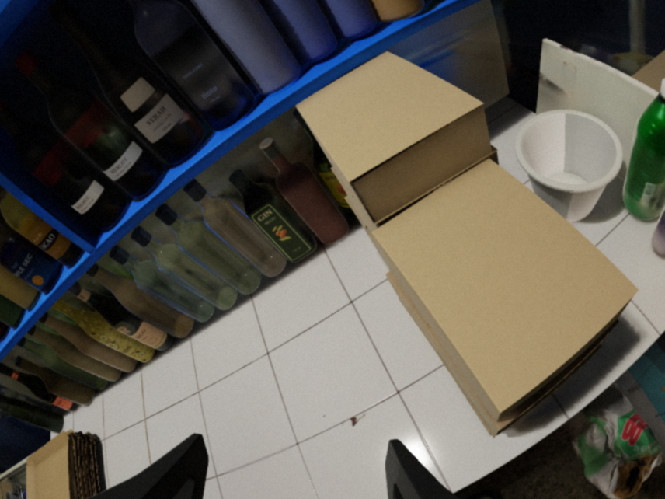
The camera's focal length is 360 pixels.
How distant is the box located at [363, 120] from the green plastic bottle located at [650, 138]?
roughly 42.4 cm
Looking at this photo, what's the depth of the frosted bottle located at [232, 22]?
roughly 38.0 cm
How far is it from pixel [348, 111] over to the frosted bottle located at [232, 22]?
roughly 19.5 cm
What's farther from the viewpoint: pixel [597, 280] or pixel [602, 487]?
pixel [602, 487]
